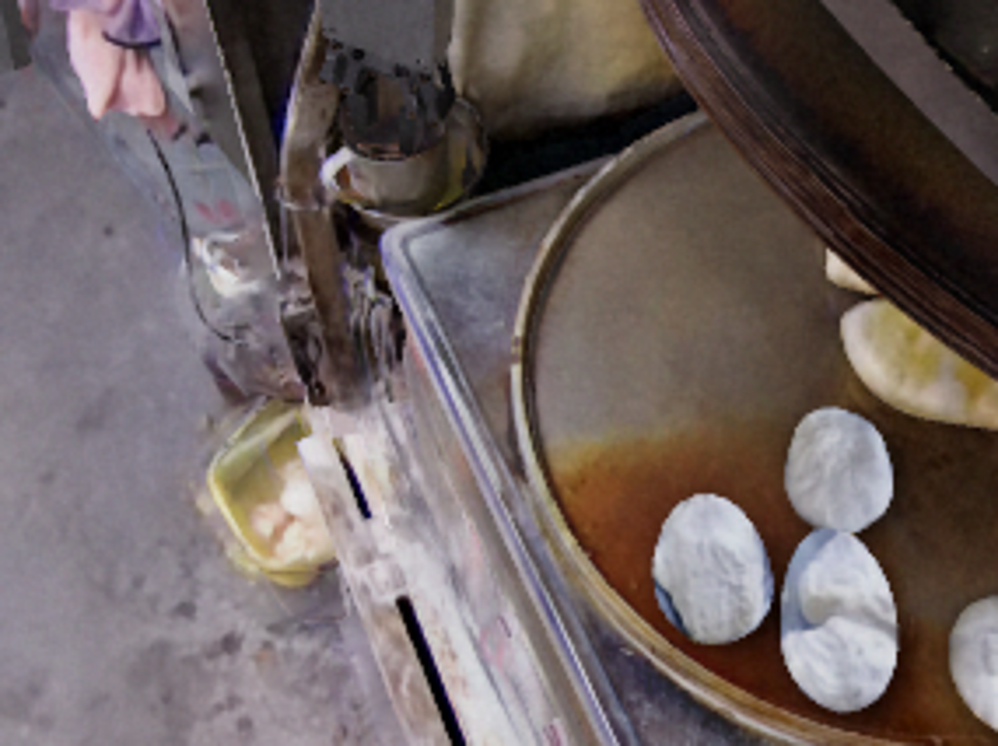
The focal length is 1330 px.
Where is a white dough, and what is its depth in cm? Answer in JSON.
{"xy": [821, 492], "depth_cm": 93.5}
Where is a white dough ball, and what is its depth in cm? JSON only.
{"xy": [985, 653], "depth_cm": 86.4}
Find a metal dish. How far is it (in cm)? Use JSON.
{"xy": [474, 159], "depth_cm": 121.3}
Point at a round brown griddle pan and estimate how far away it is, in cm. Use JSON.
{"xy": [674, 387], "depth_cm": 100.2}
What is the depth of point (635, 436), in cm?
97.6
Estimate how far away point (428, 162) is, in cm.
111.2
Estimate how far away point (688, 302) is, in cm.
104.8
